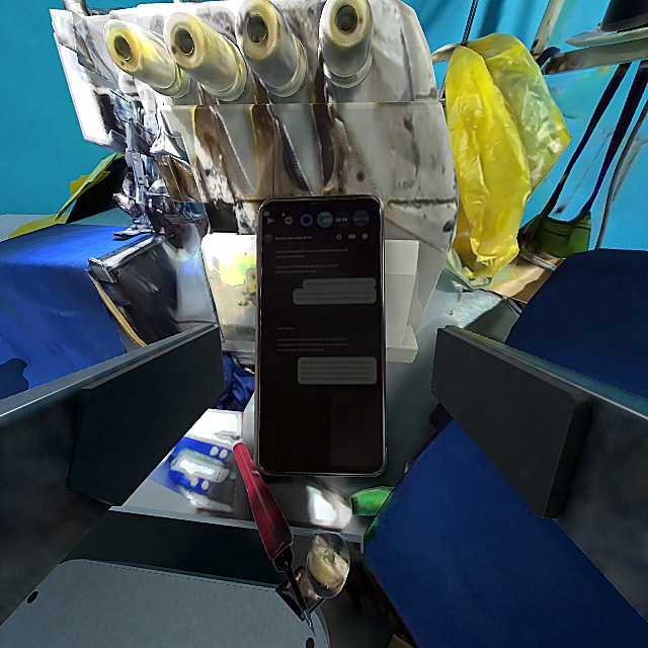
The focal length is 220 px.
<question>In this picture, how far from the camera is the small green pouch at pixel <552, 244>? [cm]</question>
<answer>It's 33.0 cm away.</answer>
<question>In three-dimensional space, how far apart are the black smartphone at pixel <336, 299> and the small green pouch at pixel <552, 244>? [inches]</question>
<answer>They're about 15.9 in apart.</answer>
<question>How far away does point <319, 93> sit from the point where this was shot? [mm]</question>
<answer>It's about 115 mm away.</answer>
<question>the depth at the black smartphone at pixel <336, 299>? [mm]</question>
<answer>The depth is 129 mm.</answer>
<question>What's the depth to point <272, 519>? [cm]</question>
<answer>I'd say 10.7 cm.</answer>
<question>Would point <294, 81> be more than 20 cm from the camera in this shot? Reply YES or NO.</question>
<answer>NO</answer>
